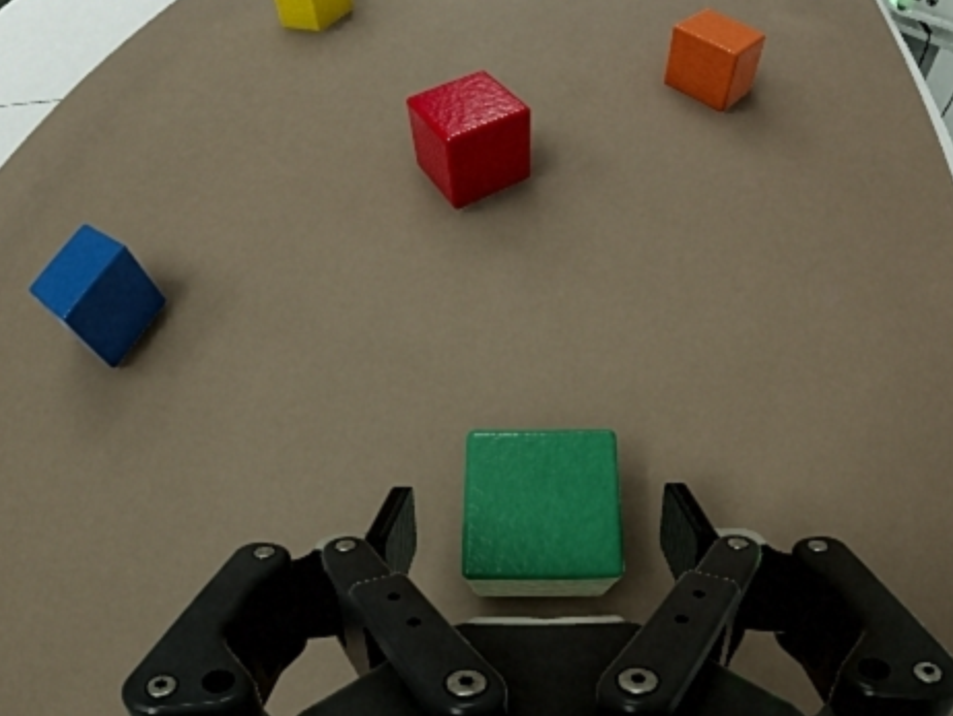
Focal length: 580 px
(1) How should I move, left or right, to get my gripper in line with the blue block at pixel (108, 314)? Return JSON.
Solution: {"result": "left"}
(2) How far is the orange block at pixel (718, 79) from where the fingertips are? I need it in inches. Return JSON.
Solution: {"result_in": 11.8}
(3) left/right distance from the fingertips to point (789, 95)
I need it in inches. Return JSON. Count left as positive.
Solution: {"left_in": -7.5}
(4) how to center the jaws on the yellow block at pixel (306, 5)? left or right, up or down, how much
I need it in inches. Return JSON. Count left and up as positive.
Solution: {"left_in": 7.4, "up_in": 11.6}
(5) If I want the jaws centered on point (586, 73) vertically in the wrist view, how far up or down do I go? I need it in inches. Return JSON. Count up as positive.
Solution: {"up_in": 8.1}
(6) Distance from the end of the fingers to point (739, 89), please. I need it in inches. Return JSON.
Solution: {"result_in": 12.6}
